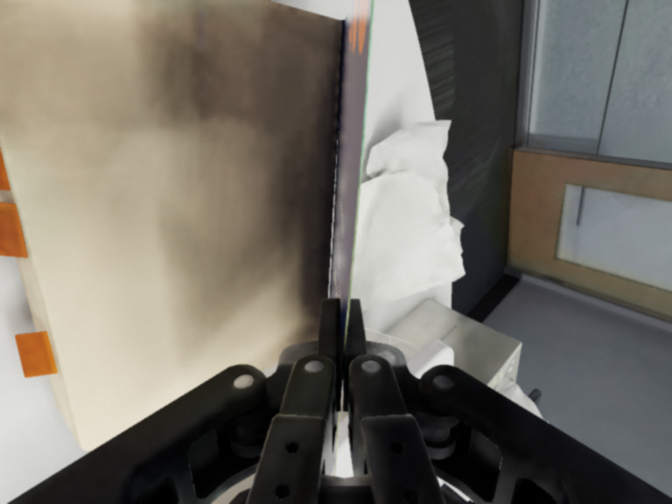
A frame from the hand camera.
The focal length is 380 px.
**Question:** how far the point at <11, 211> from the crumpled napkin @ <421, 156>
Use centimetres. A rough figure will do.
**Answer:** 29

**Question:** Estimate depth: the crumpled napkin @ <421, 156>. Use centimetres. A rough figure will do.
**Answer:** 34

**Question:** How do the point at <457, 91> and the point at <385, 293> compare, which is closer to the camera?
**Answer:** point at <385, 293>

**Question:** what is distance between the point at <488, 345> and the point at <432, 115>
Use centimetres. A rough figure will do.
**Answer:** 26

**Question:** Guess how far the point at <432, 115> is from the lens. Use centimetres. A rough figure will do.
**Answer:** 40

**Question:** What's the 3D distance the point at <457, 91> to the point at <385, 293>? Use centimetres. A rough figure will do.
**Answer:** 154

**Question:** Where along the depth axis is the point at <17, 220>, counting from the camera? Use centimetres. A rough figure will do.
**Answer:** 16

